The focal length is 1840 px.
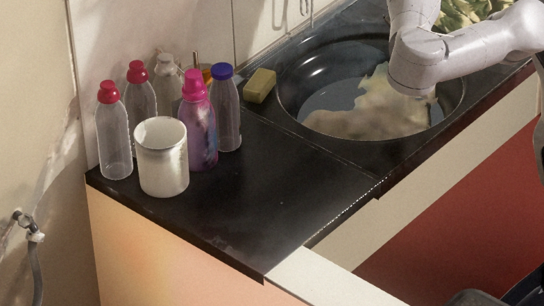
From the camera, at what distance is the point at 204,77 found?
4.111 m

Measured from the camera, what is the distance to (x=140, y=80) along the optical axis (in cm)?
390.0

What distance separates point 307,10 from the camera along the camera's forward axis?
4306 millimetres

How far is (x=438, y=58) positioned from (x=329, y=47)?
0.874 meters

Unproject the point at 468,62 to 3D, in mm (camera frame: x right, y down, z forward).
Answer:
(392, -181, 3664)

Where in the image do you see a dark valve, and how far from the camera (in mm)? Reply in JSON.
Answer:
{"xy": [30, 236], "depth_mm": 3841}

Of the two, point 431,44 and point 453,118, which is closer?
point 431,44

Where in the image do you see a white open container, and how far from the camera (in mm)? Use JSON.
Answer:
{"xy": [153, 134], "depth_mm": 3938}

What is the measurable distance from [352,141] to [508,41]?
1.668 feet

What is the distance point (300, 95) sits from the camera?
14.365 ft

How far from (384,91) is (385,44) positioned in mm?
142

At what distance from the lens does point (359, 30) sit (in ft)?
14.558

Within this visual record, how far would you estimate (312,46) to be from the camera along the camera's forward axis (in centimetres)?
440.9

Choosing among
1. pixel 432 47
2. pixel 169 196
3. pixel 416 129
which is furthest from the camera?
pixel 416 129

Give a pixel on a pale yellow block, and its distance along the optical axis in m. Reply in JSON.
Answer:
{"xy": [255, 87], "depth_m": 4.195}

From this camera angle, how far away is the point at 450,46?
3645 millimetres

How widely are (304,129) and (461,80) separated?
1.448 ft

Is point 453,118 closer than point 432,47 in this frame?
No

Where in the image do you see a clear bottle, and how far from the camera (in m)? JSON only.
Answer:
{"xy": [105, 122], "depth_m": 3.873}

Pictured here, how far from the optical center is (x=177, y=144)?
3.843 metres

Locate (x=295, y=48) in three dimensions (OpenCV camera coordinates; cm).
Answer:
(5.7, -24.7, 437.4)
